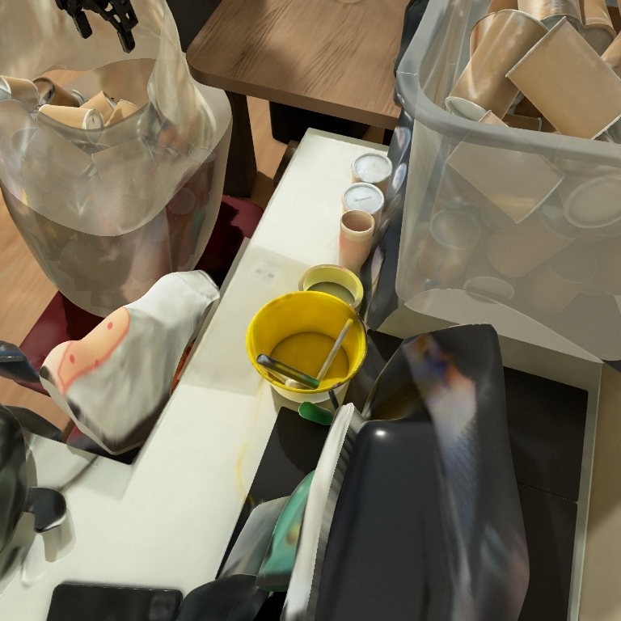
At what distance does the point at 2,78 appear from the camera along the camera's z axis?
0.949 meters

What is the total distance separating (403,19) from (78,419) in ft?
3.269

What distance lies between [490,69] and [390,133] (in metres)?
0.962

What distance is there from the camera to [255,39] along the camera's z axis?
1017 mm

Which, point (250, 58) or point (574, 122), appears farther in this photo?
point (250, 58)

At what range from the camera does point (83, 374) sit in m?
0.678

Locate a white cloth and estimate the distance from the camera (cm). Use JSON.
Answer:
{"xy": [128, 370], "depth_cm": 73.0}

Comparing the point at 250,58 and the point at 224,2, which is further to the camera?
the point at 224,2

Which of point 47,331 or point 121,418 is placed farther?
point 47,331

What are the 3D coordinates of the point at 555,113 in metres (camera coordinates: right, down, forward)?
(0.227, -0.182, 0.455)

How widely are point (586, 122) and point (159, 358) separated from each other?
0.636 meters

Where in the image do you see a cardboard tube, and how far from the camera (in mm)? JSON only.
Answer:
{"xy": [556, 60], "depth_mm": 431}

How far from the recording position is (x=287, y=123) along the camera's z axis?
1822mm

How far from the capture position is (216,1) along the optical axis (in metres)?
1.178

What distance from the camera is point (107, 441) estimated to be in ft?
2.286

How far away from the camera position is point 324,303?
70.3cm

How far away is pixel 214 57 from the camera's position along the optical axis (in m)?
0.992

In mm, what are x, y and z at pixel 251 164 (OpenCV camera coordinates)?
(-210, -524, 1765)

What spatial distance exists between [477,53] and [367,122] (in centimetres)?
44.1
